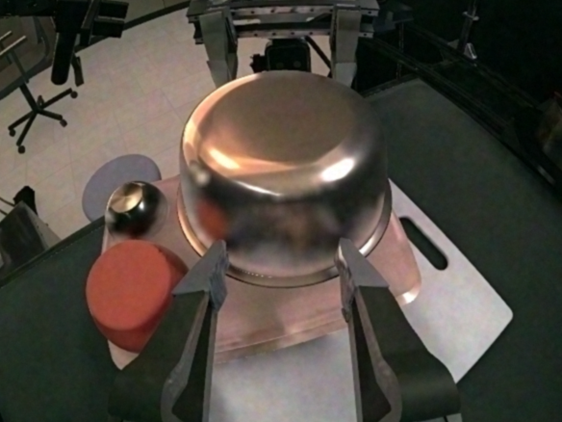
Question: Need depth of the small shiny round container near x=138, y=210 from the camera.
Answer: 0.196m

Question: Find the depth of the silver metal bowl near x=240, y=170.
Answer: 0.115m

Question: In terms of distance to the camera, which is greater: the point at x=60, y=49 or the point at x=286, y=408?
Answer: The point at x=60, y=49

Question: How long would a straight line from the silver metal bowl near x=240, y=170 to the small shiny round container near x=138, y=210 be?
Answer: 0.114m

